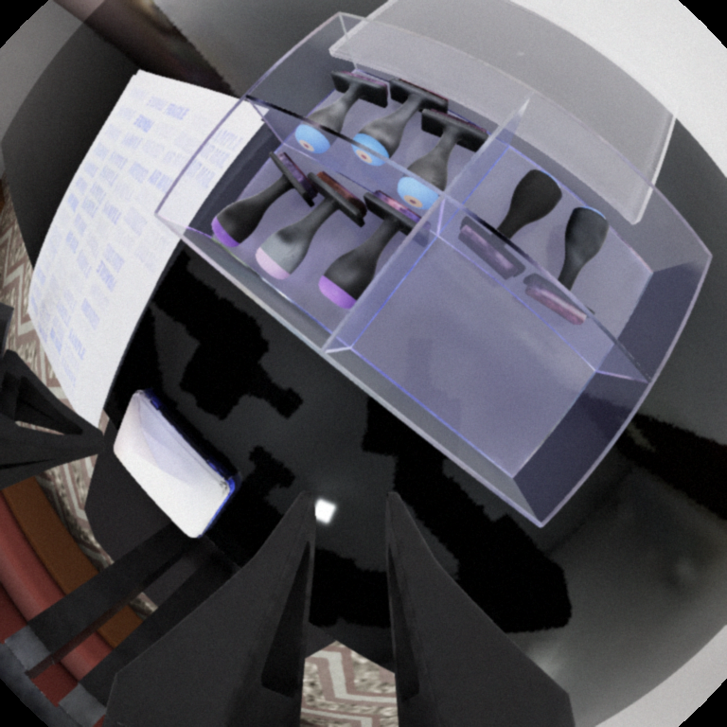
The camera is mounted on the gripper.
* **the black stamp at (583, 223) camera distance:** 13.0 cm
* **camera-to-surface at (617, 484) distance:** 15.6 cm
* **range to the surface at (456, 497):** 17.4 cm
